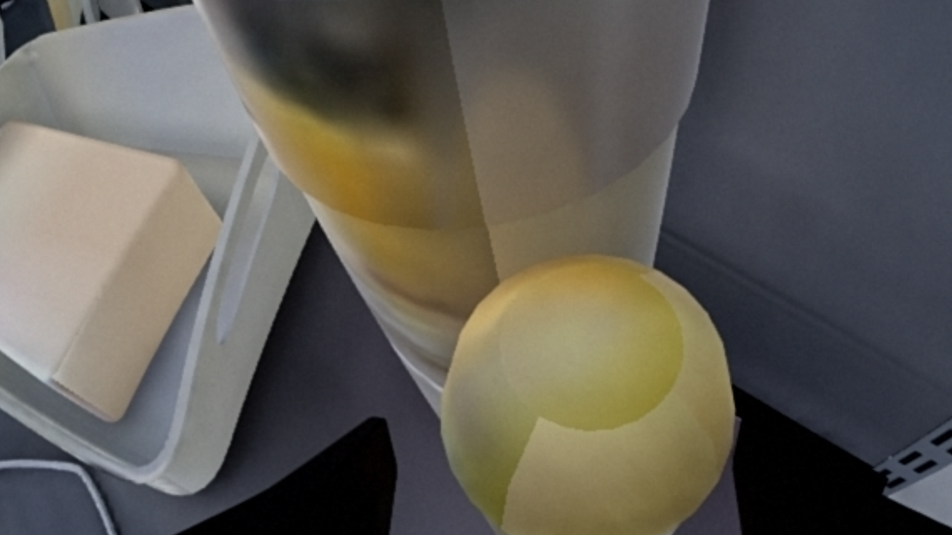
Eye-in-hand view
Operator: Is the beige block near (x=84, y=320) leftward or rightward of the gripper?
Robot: Left, judging by the image.
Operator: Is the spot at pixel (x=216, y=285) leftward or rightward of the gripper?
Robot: Left, judging by the image.
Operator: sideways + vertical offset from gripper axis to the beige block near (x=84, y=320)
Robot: It's 18.0 centimetres left and 2.9 centimetres down in the gripper's frame.
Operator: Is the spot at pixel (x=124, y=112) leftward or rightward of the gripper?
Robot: Left, judging by the image.
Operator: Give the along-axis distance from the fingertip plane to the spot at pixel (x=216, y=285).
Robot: The spot at pixel (x=216, y=285) is 5.9 centimetres ahead.
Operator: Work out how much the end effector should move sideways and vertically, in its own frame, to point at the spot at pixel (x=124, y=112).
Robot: The sideways and vertical offset from the gripper's axis to the spot at pixel (x=124, y=112) is 24.9 centimetres left and 1.9 centimetres up.
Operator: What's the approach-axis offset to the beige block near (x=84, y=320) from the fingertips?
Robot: 7.0 centimetres more.
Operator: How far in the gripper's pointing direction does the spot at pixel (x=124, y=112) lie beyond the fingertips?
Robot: 20.5 centimetres.
